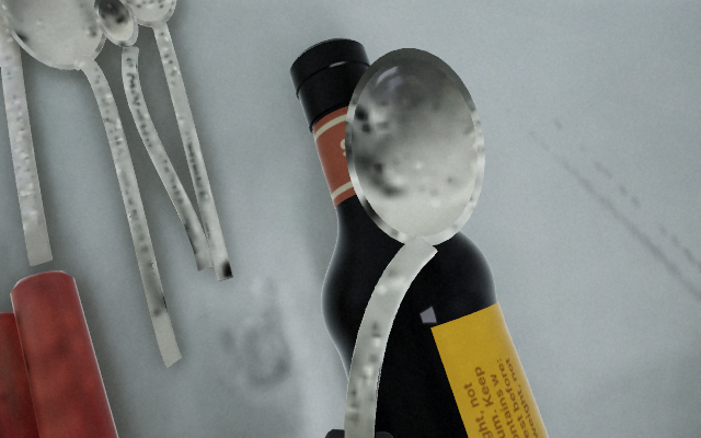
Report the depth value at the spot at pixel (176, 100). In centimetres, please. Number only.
21.2

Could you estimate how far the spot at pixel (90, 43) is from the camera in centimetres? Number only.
22.1

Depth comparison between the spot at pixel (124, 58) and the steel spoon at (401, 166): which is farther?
spot at pixel (124, 58)

